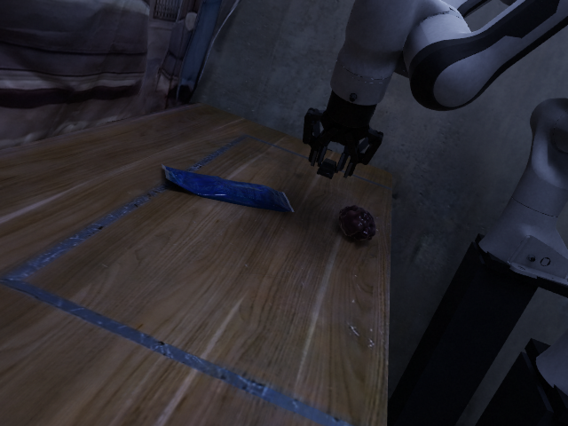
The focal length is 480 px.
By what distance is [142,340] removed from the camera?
1.755 feet

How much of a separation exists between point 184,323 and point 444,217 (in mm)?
1304

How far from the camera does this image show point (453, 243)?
67.14 inches

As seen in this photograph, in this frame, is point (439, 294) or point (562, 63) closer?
point (562, 63)

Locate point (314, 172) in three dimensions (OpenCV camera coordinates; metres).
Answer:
(0.088, -0.116, 1.374)

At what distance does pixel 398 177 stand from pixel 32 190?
4.020 ft

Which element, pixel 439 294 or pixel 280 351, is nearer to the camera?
pixel 280 351

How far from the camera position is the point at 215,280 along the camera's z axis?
69.2cm

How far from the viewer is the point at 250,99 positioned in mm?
1728

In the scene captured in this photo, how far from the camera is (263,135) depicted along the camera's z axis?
62.45 inches

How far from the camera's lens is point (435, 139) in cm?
161.9

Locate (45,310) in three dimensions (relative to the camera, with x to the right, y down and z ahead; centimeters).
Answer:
(-26.4, 10.8, 53.0)

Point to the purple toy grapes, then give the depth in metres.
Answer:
(358, 224), 0.961 metres

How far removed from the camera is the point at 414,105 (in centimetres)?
160.3

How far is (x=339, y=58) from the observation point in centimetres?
71.3

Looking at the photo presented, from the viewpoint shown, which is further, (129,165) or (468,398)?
(468,398)

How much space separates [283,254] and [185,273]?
0.21 m

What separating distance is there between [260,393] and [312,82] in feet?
4.32
